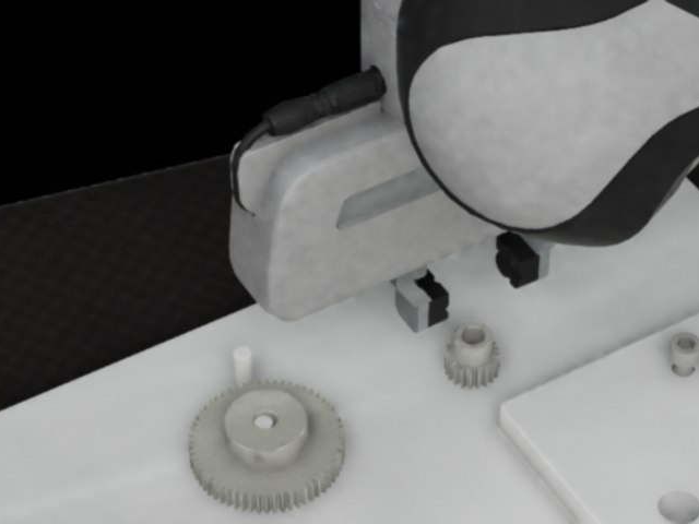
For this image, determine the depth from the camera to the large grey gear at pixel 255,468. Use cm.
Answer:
94.2 cm
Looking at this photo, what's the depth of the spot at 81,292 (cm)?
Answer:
103.5 cm
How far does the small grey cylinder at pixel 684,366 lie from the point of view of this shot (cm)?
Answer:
96.1 cm
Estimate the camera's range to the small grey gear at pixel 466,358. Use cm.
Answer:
97.6 cm
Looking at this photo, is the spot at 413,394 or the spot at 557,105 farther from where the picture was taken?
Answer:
The spot at 413,394
